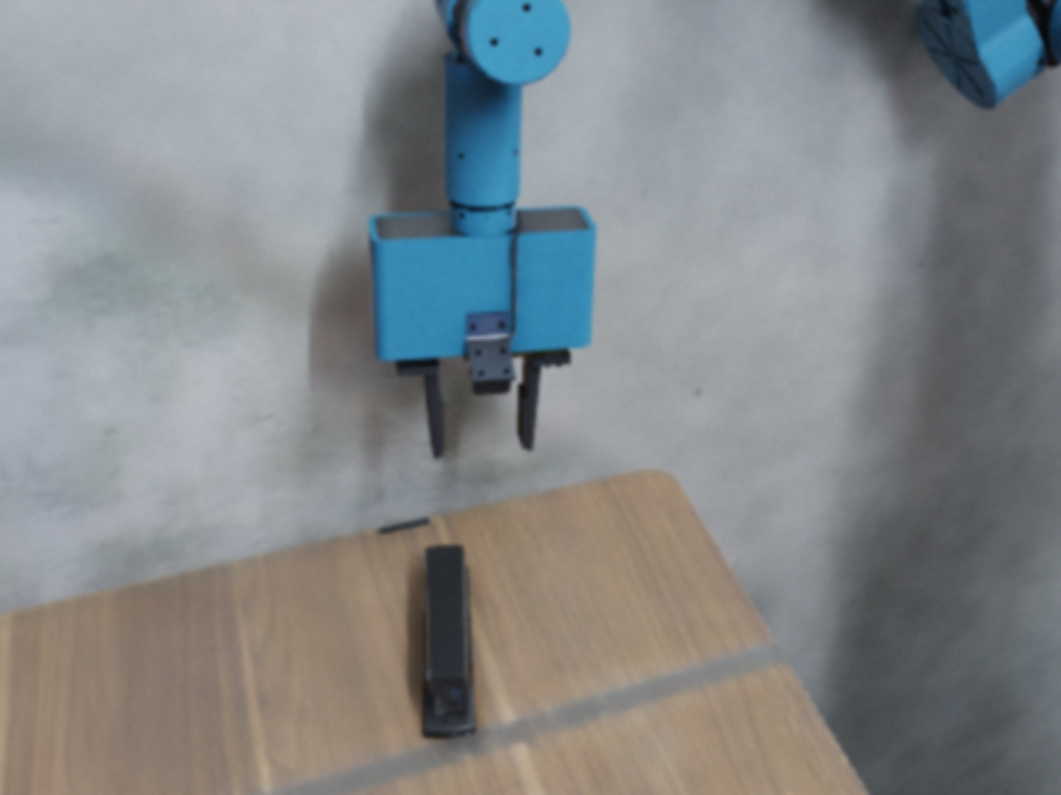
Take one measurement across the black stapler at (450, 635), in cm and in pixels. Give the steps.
Real size ~ 15.0 cm
Opposite edges: (450, 545), (450, 737)
Apparent size = 737 - 545 = 192 px
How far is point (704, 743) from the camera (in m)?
0.86
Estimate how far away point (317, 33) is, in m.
0.77
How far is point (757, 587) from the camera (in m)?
1.25
